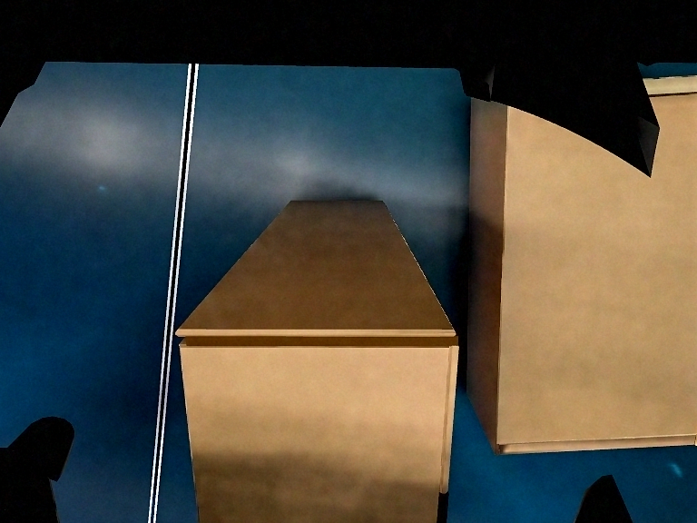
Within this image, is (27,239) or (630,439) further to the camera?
(27,239)

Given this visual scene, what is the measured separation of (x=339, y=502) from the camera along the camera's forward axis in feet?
0.33

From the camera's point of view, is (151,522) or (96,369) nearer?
(96,369)

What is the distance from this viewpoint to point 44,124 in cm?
25.3

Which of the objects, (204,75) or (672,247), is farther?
(204,75)

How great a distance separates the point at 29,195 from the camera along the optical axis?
264 millimetres

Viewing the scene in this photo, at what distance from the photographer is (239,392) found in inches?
3.60

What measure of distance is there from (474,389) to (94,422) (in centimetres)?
25.9

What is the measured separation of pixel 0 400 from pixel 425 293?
1.095 ft

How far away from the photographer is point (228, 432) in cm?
9.4

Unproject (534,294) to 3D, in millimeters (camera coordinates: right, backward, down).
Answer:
(91, -216, 16)

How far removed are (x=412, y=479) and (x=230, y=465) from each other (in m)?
0.04

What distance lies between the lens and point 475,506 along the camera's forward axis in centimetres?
32.8

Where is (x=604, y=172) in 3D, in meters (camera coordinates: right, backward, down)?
(0.116, -0.200, -0.041)

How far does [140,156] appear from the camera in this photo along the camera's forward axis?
0.26 meters

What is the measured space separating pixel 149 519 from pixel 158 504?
0.64 inches

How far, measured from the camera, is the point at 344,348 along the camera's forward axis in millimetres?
89
